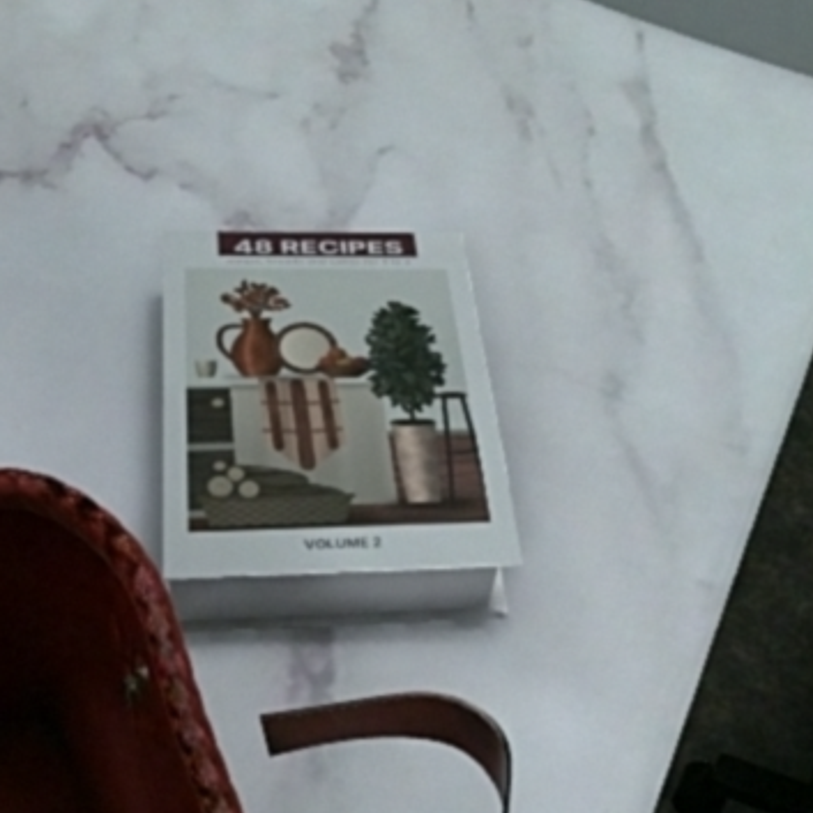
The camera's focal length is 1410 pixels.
40 cm wide hole, the white box pass or not
=> yes
